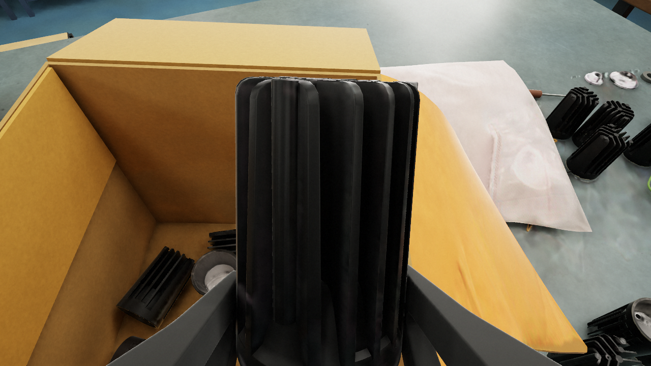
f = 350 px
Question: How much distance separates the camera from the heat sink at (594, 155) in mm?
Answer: Approximately 505mm.

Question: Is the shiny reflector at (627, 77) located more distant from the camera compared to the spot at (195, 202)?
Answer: Yes

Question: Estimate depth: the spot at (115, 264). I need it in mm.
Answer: It's about 365mm away.

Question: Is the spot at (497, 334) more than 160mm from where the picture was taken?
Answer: No

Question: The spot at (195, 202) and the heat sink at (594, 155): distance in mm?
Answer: roughly 559mm

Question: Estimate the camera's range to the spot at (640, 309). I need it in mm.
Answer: Around 362mm.

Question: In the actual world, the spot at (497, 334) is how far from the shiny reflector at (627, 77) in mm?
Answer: ~871mm

